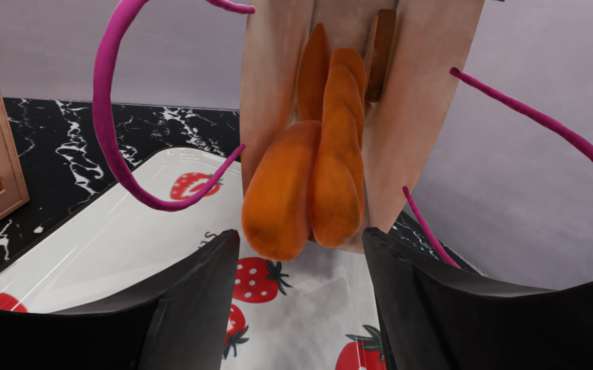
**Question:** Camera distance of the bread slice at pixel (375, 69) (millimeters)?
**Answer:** 334 millimeters

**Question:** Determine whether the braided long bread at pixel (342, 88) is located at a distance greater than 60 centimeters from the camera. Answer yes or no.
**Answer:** no

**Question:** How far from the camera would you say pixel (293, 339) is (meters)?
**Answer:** 0.202 meters

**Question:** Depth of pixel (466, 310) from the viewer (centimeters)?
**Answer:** 6.3 centimeters

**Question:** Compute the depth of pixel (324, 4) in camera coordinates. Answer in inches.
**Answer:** 14.4 inches

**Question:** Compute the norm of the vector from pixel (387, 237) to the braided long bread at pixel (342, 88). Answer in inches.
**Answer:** 6.8 inches

